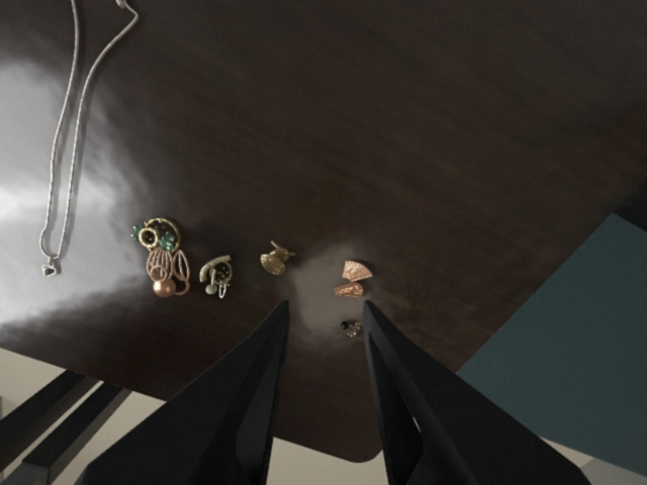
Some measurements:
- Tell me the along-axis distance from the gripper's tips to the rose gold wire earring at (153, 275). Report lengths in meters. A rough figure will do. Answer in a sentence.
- For the fingertips to be even with the rose gold wire earring at (153, 275), the arm must advance 0.04 meters.
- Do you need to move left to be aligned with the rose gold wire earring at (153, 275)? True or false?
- true
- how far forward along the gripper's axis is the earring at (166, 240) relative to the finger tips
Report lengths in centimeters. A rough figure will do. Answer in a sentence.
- The forward distance from the fingertips along the gripper's axis to the earring at (166, 240) is 5 centimeters.
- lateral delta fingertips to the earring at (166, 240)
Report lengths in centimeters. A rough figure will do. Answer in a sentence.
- The lateral shift required before the jaws line up with the earring at (166, 240) is 11 centimeters to the left.
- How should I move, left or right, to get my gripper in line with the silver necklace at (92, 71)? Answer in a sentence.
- The lateral correction needed for the silver necklace at (92, 71) is to the left.
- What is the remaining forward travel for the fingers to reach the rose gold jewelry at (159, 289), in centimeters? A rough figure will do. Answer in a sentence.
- The axial distance from the jaws to the rose gold jewelry at (159, 289) is 4 centimeters.
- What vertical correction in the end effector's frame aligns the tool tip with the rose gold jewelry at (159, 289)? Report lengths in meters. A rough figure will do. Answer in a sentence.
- The TCP, moving up or down in the tool frame to center on the rose gold jewelry at (159, 289), needs to go 0.02 meters down.
